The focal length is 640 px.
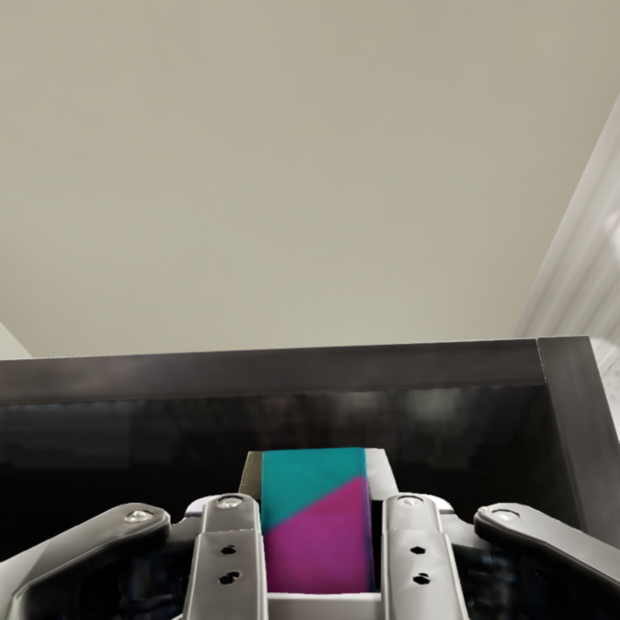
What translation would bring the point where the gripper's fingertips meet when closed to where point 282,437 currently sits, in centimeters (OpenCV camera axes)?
(-1.8, 2.5, 19.3)

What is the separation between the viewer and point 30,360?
338mm

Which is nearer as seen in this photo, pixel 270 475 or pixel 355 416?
pixel 270 475

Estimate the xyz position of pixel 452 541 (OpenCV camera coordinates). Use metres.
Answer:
(0.029, 0.047, 0.129)

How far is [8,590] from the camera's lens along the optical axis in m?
0.100

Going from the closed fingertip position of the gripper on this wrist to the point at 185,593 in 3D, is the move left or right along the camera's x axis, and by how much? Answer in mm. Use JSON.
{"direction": "left", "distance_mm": 27}

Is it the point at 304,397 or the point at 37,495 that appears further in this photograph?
the point at 37,495

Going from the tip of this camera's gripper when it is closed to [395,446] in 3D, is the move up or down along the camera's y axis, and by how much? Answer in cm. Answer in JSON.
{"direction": "down", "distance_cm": 3.3}

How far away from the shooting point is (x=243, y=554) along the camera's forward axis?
10.3 cm

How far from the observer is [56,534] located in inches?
22.48

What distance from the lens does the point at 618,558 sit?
0.110 m

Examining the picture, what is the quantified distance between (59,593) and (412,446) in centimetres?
30.4

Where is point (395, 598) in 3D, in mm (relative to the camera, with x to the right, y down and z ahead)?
(12, 41, 90)

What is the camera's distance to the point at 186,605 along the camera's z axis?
8.9 cm

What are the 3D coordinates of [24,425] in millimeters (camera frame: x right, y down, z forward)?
(-156, 64, 349)

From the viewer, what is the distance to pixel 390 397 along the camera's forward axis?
12.85 inches

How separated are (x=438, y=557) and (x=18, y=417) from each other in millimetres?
295

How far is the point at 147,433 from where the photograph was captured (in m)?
0.363

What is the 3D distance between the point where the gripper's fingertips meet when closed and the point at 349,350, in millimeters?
155

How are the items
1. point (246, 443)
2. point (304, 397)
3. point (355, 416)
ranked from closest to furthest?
point (304, 397) → point (355, 416) → point (246, 443)

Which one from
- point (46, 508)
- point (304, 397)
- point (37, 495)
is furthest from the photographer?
point (46, 508)

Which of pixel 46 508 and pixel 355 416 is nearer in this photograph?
pixel 355 416

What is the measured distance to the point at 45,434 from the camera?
361mm

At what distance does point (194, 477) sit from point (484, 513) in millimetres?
336

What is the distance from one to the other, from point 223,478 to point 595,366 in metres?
0.251

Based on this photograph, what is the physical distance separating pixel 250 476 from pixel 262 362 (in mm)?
173

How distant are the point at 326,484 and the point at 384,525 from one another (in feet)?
0.073
